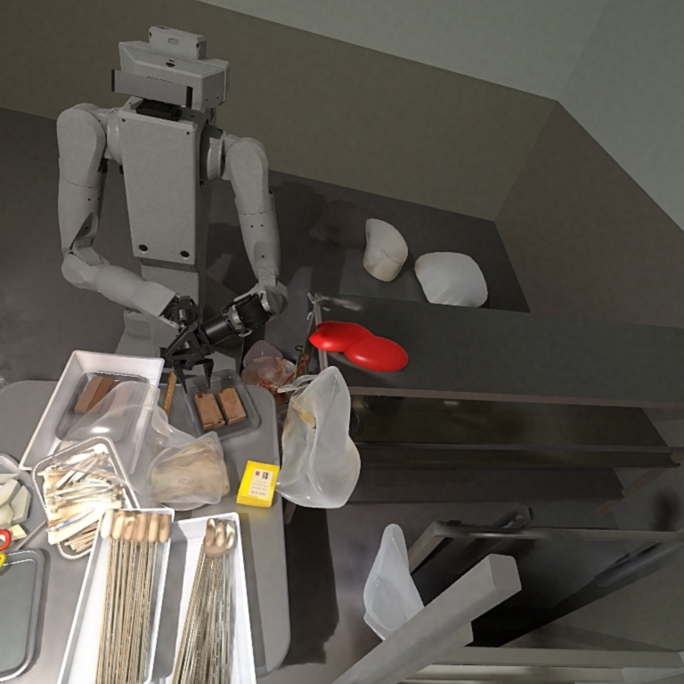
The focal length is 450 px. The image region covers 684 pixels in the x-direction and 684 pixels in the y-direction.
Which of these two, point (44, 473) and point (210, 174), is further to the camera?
point (210, 174)

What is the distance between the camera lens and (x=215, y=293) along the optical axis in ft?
6.352

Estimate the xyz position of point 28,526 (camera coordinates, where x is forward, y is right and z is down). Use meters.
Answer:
(1.053, -0.735, 0.433)

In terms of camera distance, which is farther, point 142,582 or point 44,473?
point 44,473

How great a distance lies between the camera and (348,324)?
1.275 meters

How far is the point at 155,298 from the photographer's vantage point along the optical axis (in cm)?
127.9

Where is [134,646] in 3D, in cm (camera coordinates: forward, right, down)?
(86.4, -39.8, 58.5)

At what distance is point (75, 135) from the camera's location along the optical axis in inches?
46.66

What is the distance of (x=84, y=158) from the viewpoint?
1219mm

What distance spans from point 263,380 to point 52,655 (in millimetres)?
1256

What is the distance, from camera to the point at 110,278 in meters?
1.333

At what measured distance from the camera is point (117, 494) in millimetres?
1054

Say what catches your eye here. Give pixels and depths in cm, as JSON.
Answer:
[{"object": "large translucent bag", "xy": [304, 470], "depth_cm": 120.0}, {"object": "large white plastic tub", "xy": [42, 438], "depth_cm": 115.8}, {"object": "food skewers", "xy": [215, 546], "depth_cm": 103.4}, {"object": "yellow tissue pack", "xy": [260, 484], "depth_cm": 120.4}]

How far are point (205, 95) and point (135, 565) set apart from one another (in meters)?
1.177

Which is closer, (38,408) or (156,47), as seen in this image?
(156,47)

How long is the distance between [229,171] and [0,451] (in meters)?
0.958

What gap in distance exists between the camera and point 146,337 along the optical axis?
1.918 metres

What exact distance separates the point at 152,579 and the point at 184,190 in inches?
37.58
